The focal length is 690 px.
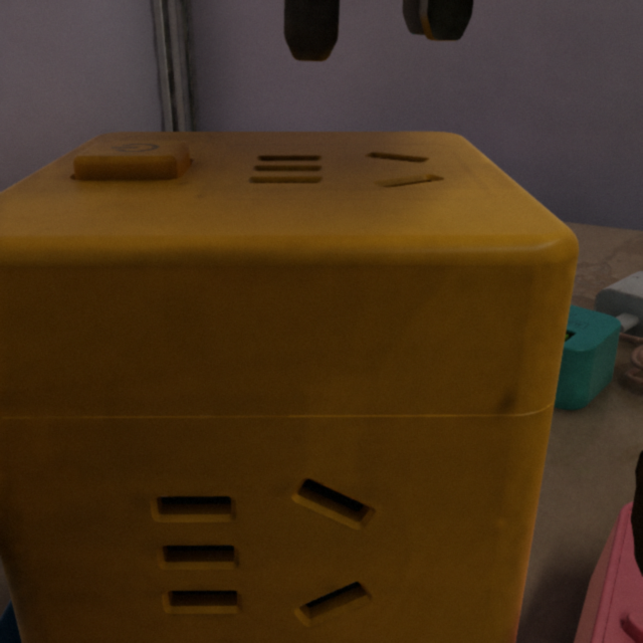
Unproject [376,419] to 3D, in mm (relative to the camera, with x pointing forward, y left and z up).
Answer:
(66, -5, -9)

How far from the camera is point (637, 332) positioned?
0.374 m

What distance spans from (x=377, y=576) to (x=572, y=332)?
0.889ft

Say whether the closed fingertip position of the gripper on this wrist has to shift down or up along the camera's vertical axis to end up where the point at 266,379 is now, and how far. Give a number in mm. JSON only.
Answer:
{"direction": "up", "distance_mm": 16}

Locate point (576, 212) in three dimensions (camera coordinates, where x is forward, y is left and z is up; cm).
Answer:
(67.6, -24.8, 10.6)

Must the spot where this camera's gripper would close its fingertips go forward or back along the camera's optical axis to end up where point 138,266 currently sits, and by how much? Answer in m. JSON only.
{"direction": "back", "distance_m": 0.023}

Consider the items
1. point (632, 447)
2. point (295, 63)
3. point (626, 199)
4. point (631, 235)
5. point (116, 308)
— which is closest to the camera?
point (116, 308)

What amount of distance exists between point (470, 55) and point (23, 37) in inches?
16.24

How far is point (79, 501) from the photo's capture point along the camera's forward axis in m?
0.070

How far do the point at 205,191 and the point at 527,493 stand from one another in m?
0.047

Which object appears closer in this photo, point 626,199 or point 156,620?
point 156,620

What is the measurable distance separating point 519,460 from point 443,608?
20mm

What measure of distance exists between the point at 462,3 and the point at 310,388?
1.72 inches

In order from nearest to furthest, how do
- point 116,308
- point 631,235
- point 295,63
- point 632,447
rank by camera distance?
point 116,308 → point 632,447 → point 631,235 → point 295,63

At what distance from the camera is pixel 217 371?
0.210 ft

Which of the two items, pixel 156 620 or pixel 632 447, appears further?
pixel 632 447

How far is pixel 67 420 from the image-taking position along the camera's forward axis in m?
0.066

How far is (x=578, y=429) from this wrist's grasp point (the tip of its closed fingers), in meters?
0.249

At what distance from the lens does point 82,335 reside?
0.062 metres

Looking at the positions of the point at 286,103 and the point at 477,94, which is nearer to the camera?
the point at 477,94

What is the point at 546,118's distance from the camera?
655mm

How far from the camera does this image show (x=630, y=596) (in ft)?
0.547

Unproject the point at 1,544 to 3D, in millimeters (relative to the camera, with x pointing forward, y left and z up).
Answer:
(73, 34, -24)

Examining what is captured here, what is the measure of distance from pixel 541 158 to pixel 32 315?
673 mm

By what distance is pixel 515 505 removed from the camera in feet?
0.233

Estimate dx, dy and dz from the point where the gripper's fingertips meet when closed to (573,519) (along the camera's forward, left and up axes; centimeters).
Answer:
(16.7, -9.3, -5.0)

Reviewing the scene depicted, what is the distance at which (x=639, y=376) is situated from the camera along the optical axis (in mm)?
346
